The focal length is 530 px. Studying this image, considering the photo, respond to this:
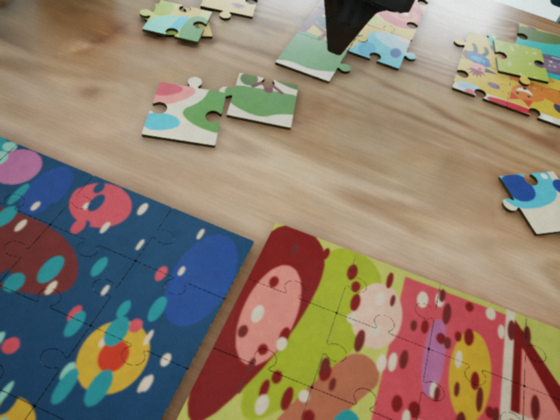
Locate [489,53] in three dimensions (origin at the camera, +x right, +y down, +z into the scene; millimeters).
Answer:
(214, -160, 543)

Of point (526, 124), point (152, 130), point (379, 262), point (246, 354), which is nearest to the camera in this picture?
point (246, 354)

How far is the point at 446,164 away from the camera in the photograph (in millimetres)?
425

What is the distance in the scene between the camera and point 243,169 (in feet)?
1.260

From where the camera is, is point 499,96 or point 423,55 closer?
point 499,96

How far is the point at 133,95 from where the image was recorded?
0.416 metres

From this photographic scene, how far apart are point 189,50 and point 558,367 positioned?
37.1cm

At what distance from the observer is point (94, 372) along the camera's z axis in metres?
0.270

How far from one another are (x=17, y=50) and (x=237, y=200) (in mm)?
228

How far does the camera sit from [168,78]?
43.7 centimetres

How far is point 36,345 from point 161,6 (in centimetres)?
33.9

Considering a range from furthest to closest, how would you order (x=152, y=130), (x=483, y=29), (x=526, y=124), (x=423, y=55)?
(x=483, y=29), (x=423, y=55), (x=526, y=124), (x=152, y=130)

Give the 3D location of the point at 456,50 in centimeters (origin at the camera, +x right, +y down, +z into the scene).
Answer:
(18.1, -16.3, 54.2)

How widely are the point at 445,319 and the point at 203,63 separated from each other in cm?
28.8

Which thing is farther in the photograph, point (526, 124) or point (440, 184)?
point (526, 124)

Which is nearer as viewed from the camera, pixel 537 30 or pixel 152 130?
pixel 152 130

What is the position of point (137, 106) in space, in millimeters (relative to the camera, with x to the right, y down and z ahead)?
(-110, -80, 409)

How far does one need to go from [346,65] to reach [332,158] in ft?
0.407

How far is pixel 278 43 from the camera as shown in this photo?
497 mm

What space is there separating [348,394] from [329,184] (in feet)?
0.515

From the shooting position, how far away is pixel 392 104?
46.5 centimetres

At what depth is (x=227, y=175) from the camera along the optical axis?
378 millimetres

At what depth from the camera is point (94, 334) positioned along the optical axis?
28.3 cm
